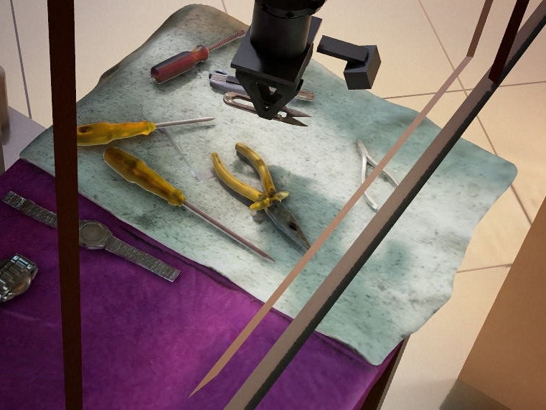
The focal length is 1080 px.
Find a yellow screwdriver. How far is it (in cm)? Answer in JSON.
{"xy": [85, 136], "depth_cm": 115.9}
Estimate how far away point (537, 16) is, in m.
0.71
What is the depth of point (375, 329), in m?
1.07
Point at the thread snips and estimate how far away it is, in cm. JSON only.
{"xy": [232, 96], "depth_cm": 116.6}
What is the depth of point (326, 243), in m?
1.13
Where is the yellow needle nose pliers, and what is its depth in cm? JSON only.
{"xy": [264, 202], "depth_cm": 113.9}
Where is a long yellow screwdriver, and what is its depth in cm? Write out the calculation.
Location: (115, 161)
Edge pixels: (104, 150), (274, 263)
Apparent size = sqrt((274 - 104)**2 + (263 - 150)**2) = 204 px
Physical size ~ 21.6 cm
Depth = focal length * physical size / apparent size = 1080 * 21.6 / 204 = 114.4 cm
